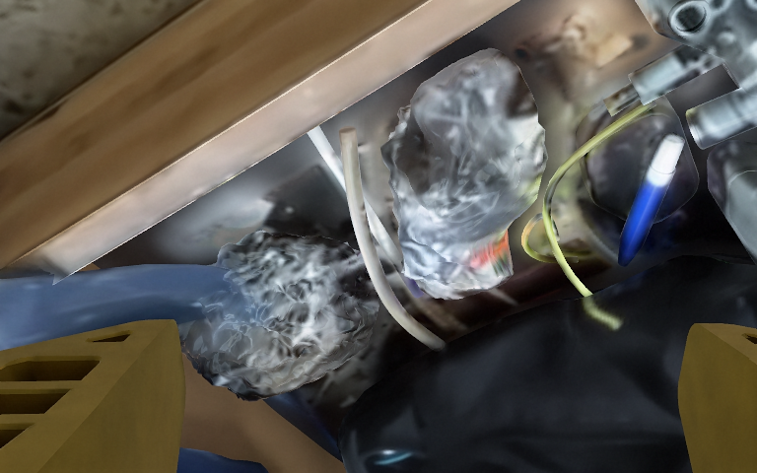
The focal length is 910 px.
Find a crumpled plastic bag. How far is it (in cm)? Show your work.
Pixel: (445, 175)
Opposite edges: (390, 188), (546, 161)
Size in the image = sqrt((546 - 390)**2 + (188 - 161)**2) = 158 px
Real size ~ 6.4 cm
Depth = focal length * real size / size in the image = 910 * 6.4 / 158 = 36.9 cm
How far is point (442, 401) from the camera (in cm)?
42.8
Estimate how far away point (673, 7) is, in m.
0.303
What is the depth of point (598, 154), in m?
0.386
